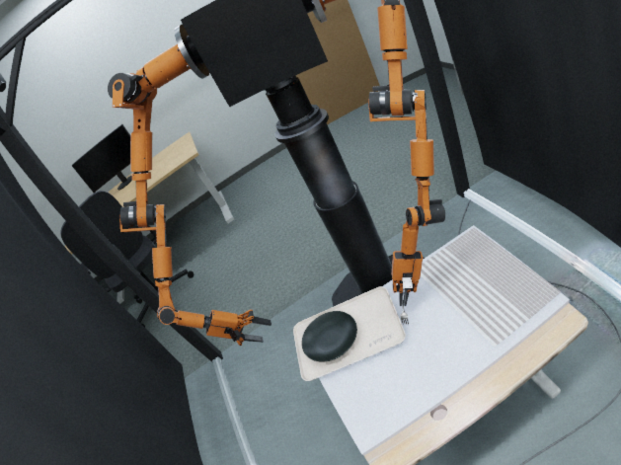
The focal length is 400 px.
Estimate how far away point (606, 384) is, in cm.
148.6
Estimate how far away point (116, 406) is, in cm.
130.7
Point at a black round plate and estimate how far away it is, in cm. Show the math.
Pixel: (325, 334)
Edges: (308, 357), (350, 315)
Apparent span = √((350 - 308)² + (357 - 315)²) = 59 px
True span ≈ 20.7 cm
Distance from the camera = focal length × true span / apparent span = 400 × 20.7 / 59 = 140.3 cm
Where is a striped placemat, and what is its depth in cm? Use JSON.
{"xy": [471, 273], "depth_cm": 134.7}
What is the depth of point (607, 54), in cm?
110.6
